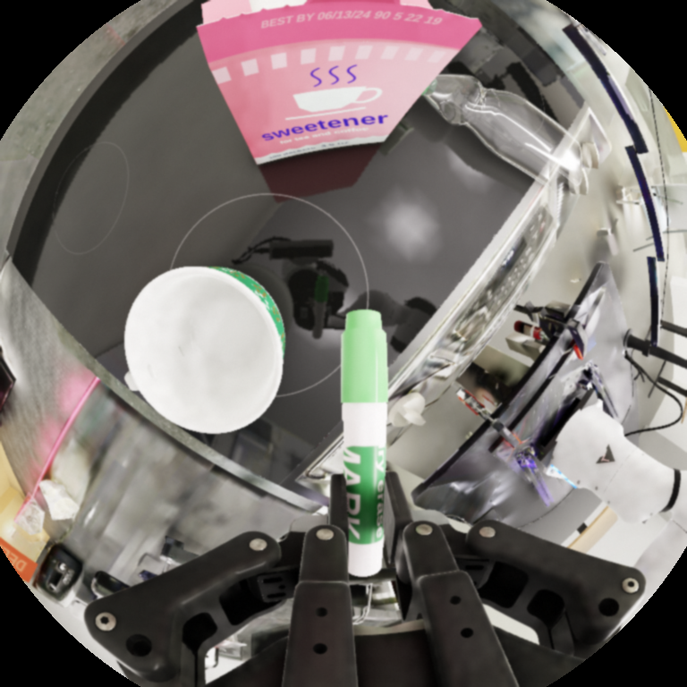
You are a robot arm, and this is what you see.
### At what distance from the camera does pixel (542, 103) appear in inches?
8.2 inches.

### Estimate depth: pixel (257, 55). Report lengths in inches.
2.7 inches.

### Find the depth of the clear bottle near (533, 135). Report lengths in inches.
6.9 inches.

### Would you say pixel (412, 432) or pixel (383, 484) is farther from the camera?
Pixel (412, 432).

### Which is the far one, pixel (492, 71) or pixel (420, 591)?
Pixel (492, 71).

